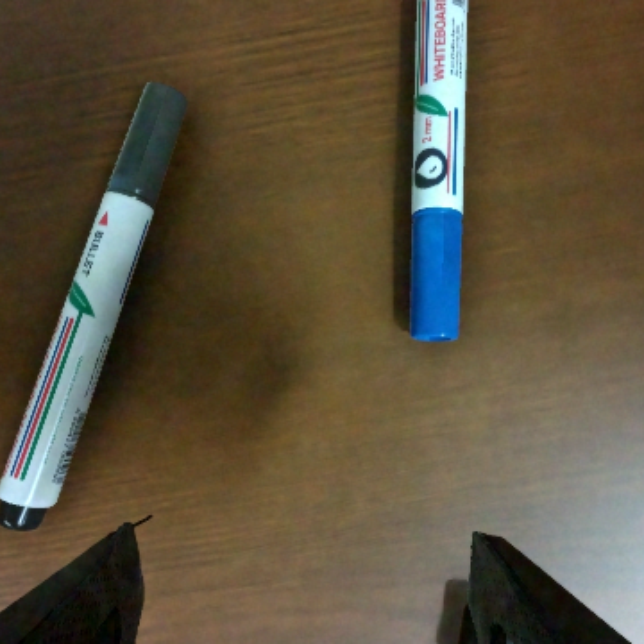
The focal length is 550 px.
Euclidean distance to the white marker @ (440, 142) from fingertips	4.8 inches.
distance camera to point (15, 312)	7.0 inches.
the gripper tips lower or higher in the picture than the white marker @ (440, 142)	Lower.
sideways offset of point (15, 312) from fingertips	Left by 3.8 inches.
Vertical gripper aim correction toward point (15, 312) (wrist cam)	Up.
